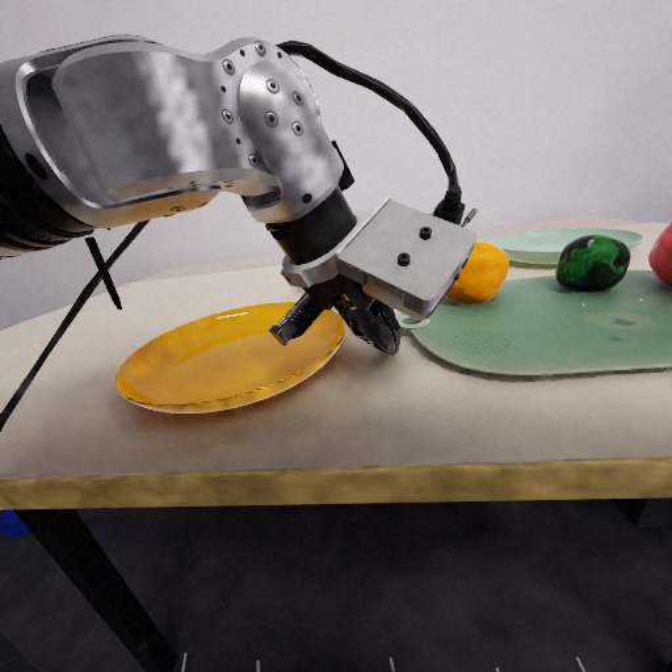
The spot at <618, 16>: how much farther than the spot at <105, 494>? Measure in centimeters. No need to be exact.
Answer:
roughly 45 centimetres
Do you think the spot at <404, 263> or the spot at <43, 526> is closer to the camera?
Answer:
the spot at <404, 263>
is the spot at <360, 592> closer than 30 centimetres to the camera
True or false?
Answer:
false
